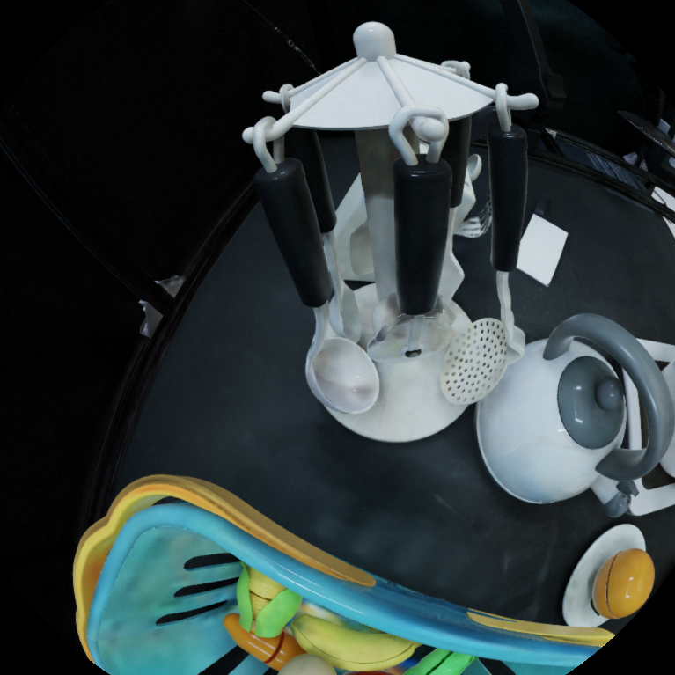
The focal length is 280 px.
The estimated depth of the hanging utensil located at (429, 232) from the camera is 2.4 in.
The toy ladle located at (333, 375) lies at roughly 7.6 in from the camera.
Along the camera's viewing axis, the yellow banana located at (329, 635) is 4.4 in out.
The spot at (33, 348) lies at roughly 5.3 in from the camera.
